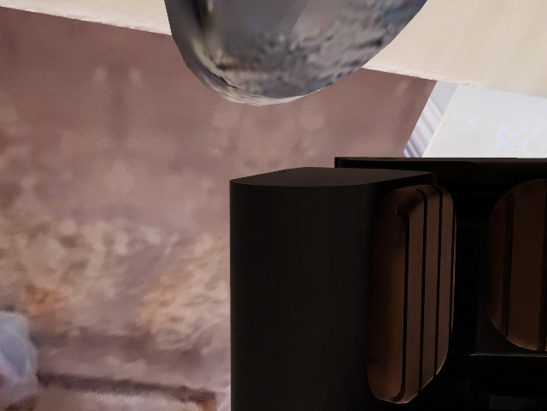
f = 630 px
Subtracting the depth of the point at column 469, row 294 from that of the point at column 512, row 9 gives 26 centimeters.
The camera is separated from the point at column 234, row 50 by 15 centimeters.
As for the point at column 368, row 168 and the point at column 355, row 26, the farther away is the point at column 355, row 26.
Seen from the camera, the point at column 538, row 169 lies at a depth of 6 centimeters.
The distance between the lens and the point at column 417, row 19 is 32 centimeters.
The 3D distance between the point at column 355, row 26 and the point at column 234, row 50 comes to 3 centimeters.
